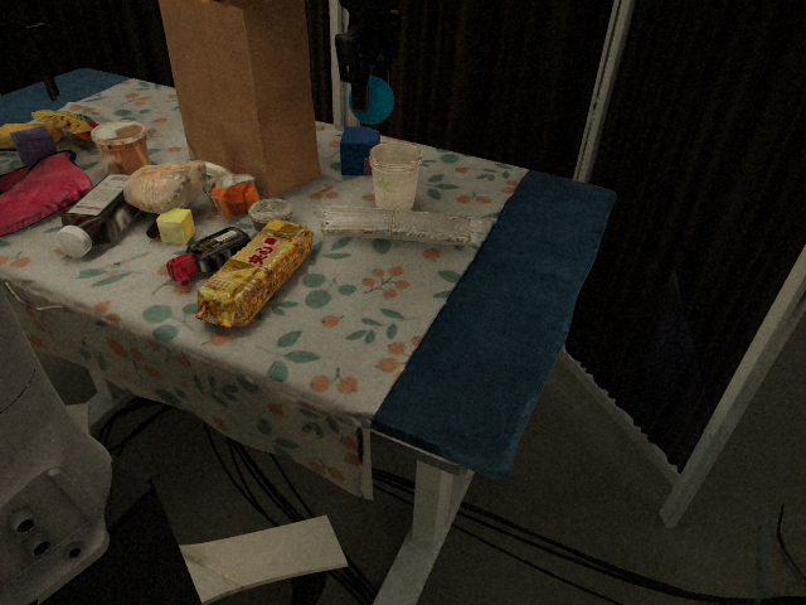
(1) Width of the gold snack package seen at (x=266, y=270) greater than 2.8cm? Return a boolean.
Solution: true
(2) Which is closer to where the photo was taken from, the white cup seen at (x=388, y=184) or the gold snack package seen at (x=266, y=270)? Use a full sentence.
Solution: Comparing the white cup seen at (x=388, y=184) with the gold snack package seen at (x=266, y=270), the nearer to the camera is the gold snack package.
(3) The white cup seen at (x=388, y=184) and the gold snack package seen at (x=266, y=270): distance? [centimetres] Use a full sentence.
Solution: The actual distance between the white cup seen at (x=388, y=184) and the gold snack package seen at (x=266, y=270) is close to 23.7cm.
